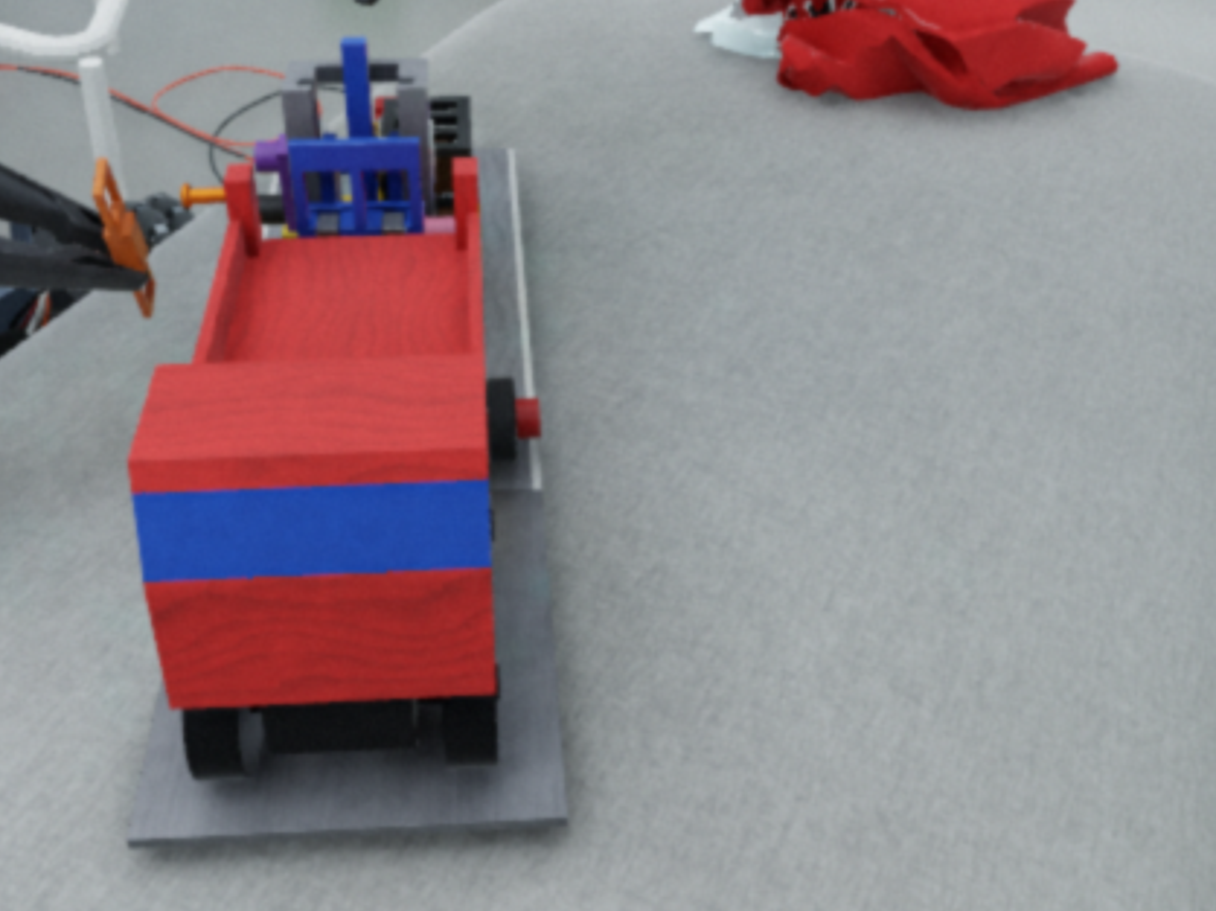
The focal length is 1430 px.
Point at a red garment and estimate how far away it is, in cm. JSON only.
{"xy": [894, 39], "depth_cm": 76.1}
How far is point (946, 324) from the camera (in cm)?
60.3
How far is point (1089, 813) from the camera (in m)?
0.421
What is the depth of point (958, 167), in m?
0.723
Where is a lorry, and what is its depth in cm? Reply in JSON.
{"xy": [306, 385], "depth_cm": 34.1}
